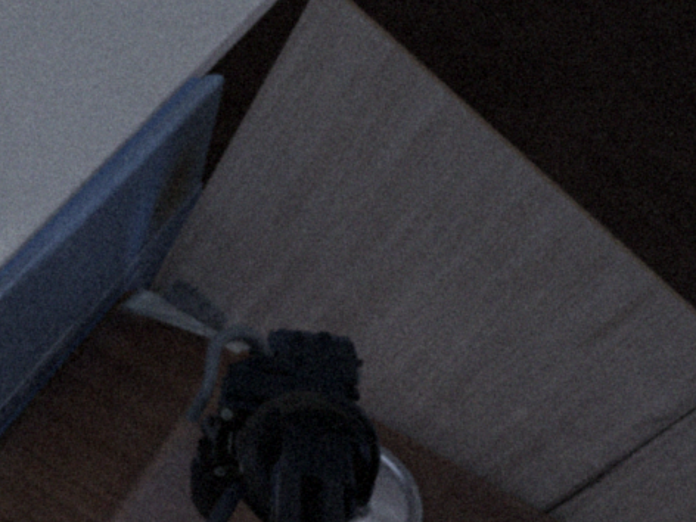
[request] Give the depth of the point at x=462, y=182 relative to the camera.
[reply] The range from the camera to the point at x=462, y=182 is 0.679 m.
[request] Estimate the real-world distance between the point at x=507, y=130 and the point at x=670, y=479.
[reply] The distance of the point at x=507, y=130 from the point at x=670, y=479 is about 1.571 m.
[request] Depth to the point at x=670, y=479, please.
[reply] The camera is separated from the point at x=670, y=479 by 0.746 m.
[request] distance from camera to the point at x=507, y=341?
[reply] The point at x=507, y=341 appears at a camera distance of 0.734 m.
